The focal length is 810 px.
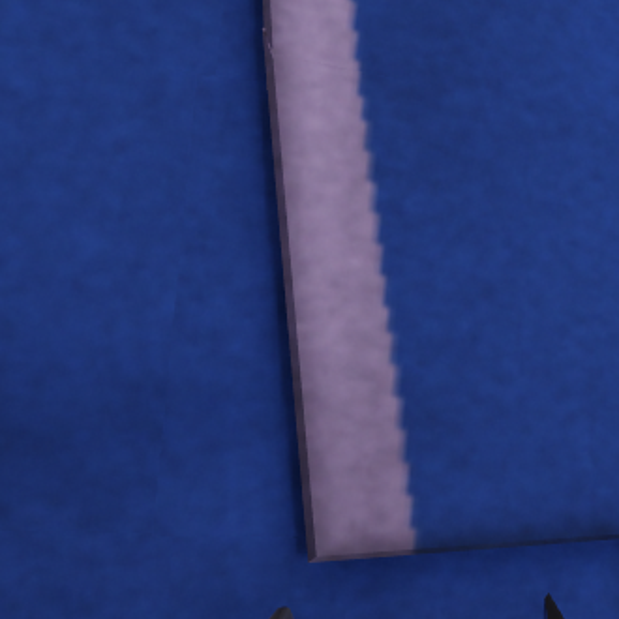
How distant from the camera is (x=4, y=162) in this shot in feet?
0.44

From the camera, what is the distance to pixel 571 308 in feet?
0.43

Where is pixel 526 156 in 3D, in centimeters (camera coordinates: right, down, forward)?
(3.8, -2.6, 13.5)

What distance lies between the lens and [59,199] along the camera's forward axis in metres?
0.14

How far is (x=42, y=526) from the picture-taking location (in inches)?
5.07

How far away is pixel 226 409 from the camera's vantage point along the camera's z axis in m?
0.13

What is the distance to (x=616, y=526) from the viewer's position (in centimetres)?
12.8

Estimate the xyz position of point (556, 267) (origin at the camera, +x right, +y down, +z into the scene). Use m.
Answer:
(0.043, -0.007, 0.133)

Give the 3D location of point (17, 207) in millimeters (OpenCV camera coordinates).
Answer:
(-43, -16, 134)

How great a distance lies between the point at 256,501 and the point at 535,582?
0.05 metres

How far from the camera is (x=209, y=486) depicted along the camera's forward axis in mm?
130

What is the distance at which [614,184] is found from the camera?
13.5cm

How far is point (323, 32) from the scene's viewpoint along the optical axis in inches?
5.33

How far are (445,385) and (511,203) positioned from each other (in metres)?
0.03
